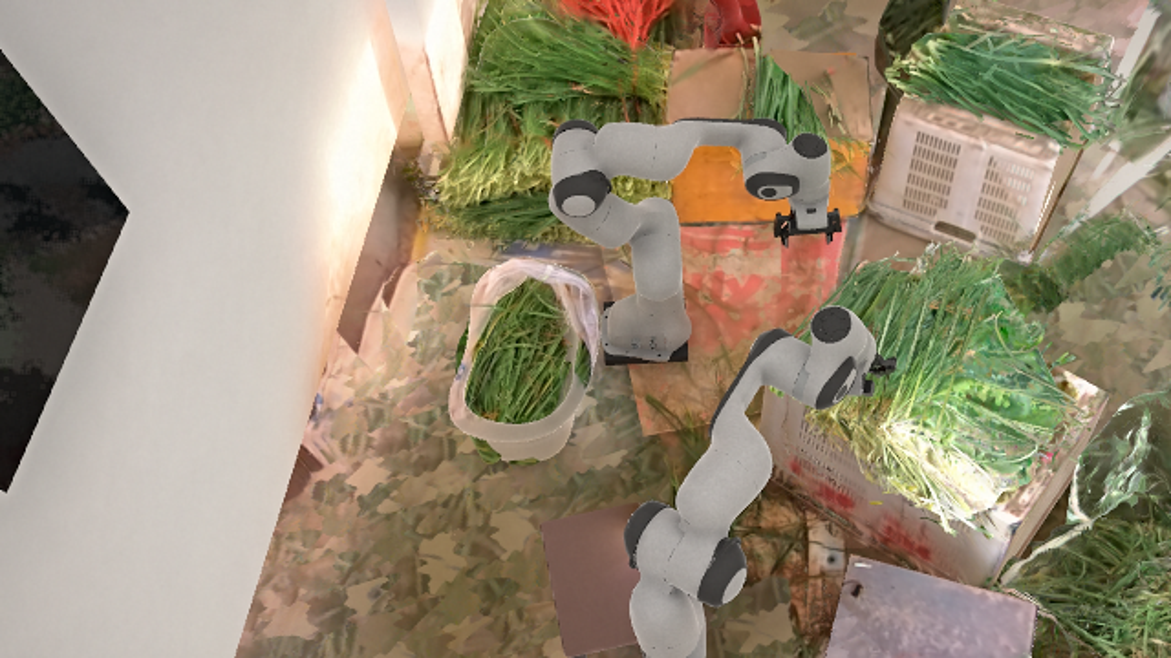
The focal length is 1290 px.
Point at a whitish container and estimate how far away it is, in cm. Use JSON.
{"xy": [513, 280], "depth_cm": 284.7}
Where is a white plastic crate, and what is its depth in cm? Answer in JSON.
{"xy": [959, 154], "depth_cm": 303.0}
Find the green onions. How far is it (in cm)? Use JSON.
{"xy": [1031, 95], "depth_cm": 299.9}
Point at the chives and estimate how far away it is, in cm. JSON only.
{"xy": [782, 108], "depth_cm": 308.6}
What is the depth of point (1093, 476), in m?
2.598
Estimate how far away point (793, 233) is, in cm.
272.9
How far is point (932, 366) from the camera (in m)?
2.507
